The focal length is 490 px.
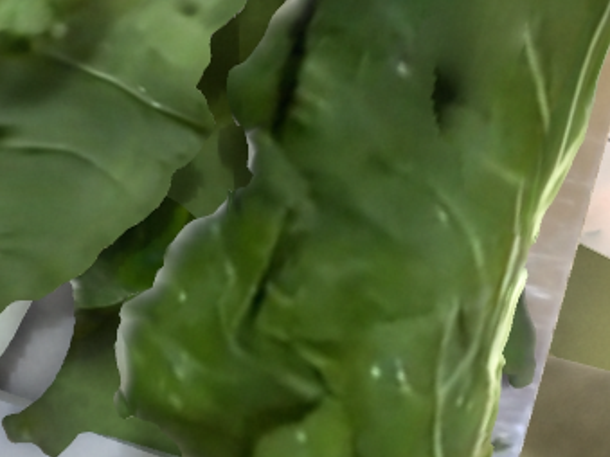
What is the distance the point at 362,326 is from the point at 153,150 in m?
0.067

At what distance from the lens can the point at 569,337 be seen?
2.341ft

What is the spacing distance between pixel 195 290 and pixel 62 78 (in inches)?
2.20

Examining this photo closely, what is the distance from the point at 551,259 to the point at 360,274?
0.368ft

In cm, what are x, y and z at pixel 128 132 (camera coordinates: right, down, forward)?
(-4.0, -2.3, 12.8)

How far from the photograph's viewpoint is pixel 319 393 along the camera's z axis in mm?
119

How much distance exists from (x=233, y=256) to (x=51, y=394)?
0.105 meters

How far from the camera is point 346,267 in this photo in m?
0.120

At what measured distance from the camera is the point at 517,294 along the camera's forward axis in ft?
0.404

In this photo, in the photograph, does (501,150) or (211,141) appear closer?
(501,150)

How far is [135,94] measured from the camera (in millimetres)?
122

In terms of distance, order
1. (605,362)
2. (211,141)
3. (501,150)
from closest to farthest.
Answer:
(501,150) < (211,141) < (605,362)

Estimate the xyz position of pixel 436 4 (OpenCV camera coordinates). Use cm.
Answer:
(3.3, -5.4, 11.9)

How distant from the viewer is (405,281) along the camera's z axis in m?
0.117

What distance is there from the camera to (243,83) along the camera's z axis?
0.433ft

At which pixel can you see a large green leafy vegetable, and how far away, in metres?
(486,8), 0.116 metres

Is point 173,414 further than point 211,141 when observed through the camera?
No

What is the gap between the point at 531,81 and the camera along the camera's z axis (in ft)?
0.374
